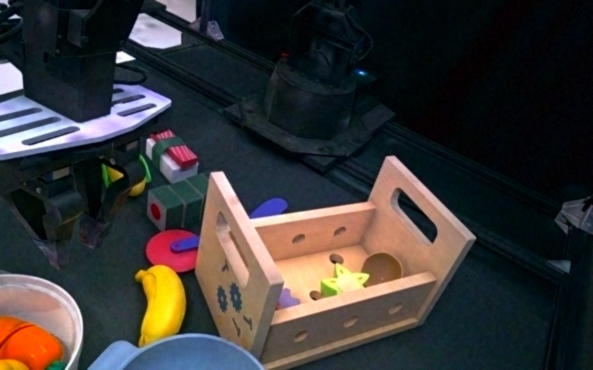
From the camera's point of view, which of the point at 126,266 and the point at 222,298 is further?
the point at 126,266

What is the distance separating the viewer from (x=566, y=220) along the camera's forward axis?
2.331 feet

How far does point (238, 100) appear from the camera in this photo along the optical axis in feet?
2.419

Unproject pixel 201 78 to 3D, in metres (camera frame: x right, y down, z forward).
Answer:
(-0.156, -0.176, 0.783)

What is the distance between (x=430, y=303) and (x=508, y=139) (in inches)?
14.84

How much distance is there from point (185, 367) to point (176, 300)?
5.9cm

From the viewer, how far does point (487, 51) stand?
69.6cm

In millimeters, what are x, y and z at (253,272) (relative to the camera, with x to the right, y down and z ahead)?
(-31, 63, 344)

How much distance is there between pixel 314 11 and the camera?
0.632m

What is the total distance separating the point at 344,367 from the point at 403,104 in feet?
1.708

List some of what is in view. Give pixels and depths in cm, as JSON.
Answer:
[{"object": "yellow banana", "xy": [170, 319], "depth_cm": 39.3}, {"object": "green sushi slice", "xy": [172, 211], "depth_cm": 49.6}, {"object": "wooden box", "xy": [248, 293], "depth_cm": 35.7}]

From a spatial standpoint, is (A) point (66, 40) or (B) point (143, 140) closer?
(A) point (66, 40)

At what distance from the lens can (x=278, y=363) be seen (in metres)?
0.405

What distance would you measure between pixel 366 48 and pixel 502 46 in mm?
240

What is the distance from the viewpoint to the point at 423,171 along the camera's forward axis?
2.467 feet

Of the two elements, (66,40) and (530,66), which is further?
(530,66)

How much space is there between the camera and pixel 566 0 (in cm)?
61.6

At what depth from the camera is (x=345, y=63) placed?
65.5 cm
